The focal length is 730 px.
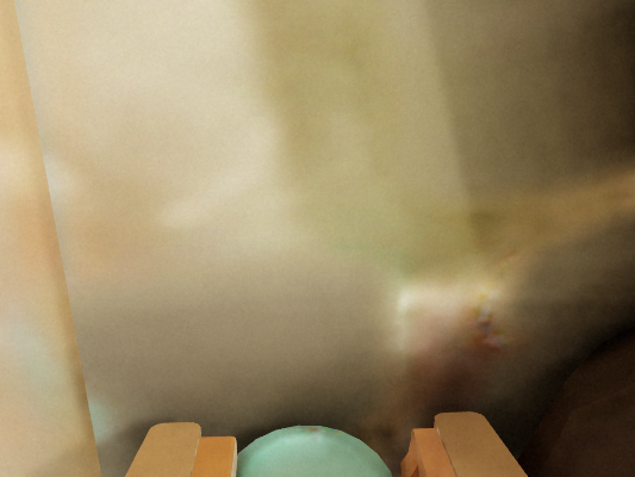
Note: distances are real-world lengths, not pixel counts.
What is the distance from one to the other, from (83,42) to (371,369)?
36 mm

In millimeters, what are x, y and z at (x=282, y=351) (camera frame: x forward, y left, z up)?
(62, 3, -10)

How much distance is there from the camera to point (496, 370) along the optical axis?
65mm

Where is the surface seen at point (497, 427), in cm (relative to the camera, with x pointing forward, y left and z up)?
(7.0, -1.7, -1.8)

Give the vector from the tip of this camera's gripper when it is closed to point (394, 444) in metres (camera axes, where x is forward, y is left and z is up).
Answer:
(0.007, -0.007, 0.002)

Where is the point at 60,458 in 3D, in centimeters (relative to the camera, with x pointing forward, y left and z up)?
(7.4, 2.6, -2.2)

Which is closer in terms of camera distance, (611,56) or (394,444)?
(611,56)

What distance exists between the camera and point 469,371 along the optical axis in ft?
0.213

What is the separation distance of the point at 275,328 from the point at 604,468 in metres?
0.028

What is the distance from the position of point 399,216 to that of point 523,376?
2.2 cm

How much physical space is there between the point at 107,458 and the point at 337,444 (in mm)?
23

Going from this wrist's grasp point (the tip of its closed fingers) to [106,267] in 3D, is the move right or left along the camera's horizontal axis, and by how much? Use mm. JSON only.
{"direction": "left", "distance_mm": 16}

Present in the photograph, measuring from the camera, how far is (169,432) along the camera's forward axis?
6.1cm

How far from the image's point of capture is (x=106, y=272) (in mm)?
56

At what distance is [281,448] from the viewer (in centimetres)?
6.2

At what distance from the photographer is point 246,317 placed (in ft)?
0.196

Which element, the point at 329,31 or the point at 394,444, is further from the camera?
the point at 394,444

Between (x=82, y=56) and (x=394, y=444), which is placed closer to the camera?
(x=82, y=56)

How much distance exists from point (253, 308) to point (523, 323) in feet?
0.075

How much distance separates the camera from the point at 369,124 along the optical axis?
5.0 centimetres

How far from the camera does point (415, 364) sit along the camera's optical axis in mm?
64

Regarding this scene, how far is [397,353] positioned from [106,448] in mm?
29

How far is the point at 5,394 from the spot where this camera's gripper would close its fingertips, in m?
0.031

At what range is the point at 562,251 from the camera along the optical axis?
0.188 feet
